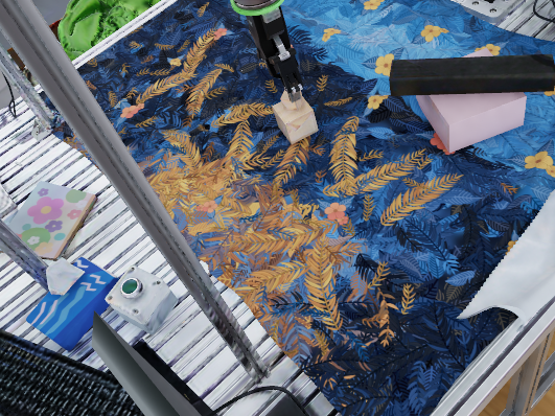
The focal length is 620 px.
- What's the as-the-crow-flies distance from the tissue pack at (73,303) to the pink box at (493,110), in m?
= 0.777
- What's the as-the-crow-flies distance from the long black block at (485,73) to the button box at (142,309), in m?
= 0.683
- What's the as-the-crow-flies distance from the spot at (500,99) to the spot at (491,240), in m?
= 0.252
- What's the as-the-crow-flies distance from the spot at (69,53) to the spot at (103,369), in m?
= 1.687
- What's the as-the-crow-flies distance from the spot at (42,69) to the spot at (454,73), in m?
= 0.776
- At what distance from the camera does the pink box at (493,110) appear, in m?
= 1.045
- What distance separates the tissue pack at (73,303) from the camera, in m?
= 1.045
